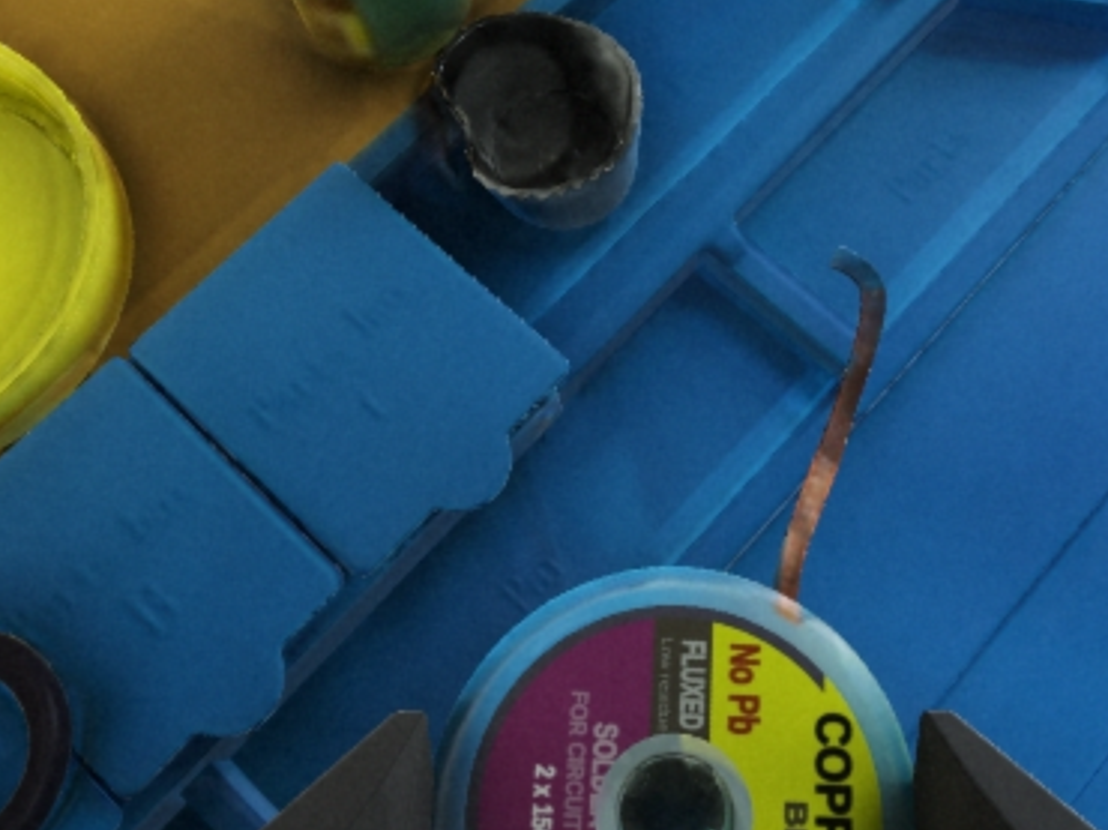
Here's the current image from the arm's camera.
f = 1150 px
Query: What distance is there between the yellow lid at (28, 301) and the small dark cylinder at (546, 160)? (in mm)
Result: 87
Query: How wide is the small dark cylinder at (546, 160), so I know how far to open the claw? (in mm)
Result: 29
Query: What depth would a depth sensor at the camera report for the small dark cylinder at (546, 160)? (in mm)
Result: 190
